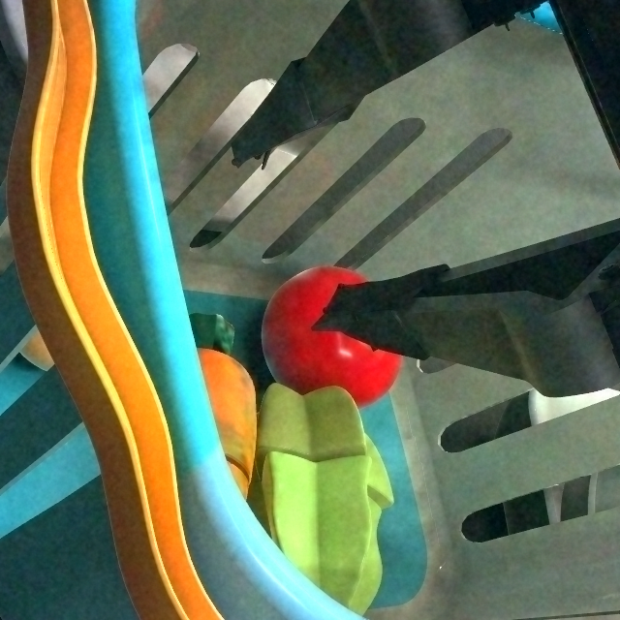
Is point column 76, row 27 nearer the camera than point column 240, row 444, or is it the reverse?

point column 76, row 27

How far does point column 180, row 418 lie from the point of view of this shot (millimetres)? Number only.

285

How far does the camera sit from point column 46, row 418 (millimetres)? Number only.

348

For the log: distance between point column 359, row 222 and point column 554, row 409 (millimetres)? Number only.

97

Estimate the distance that separates point column 76, row 27 and point column 307, row 386. In millimetres, please. Number only.

178

